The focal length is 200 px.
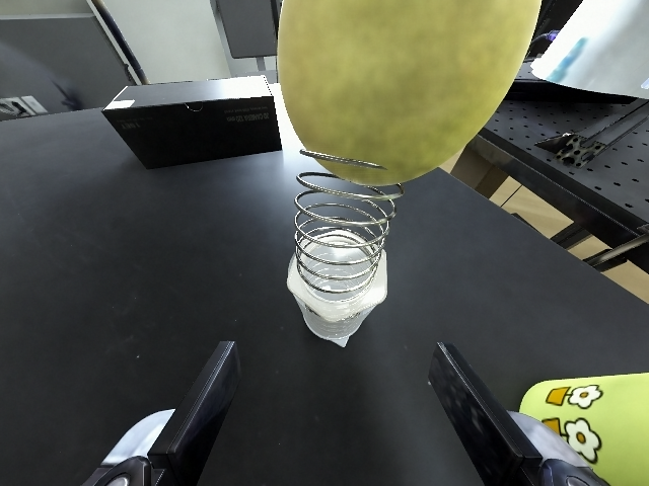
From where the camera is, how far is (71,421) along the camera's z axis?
122 millimetres

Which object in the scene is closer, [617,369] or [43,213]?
[617,369]

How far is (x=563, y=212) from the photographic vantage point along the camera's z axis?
0.803 feet

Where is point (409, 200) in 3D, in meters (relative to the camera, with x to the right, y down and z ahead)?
(0.107, -0.053, 0.249)

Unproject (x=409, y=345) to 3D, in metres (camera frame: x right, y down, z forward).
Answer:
(0.064, 0.078, 0.149)

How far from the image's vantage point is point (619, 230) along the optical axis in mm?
206

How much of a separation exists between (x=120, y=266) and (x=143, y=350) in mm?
95

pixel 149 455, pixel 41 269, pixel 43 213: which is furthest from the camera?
pixel 43 213

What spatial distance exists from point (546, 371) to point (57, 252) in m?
0.44

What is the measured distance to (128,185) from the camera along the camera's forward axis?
265 mm

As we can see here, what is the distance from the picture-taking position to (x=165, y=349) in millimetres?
146

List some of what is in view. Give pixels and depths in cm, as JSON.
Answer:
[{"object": "black box", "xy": [151, 94], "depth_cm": 26.2}, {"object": "yellow ball", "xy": [427, 68], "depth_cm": 4.0}]

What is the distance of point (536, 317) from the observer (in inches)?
6.37

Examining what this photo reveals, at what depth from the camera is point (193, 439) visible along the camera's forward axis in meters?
0.06

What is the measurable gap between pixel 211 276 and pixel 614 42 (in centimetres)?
55.2

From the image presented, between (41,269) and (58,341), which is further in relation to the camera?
(41,269)

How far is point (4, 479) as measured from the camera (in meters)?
0.11

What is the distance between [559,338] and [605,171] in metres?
0.25
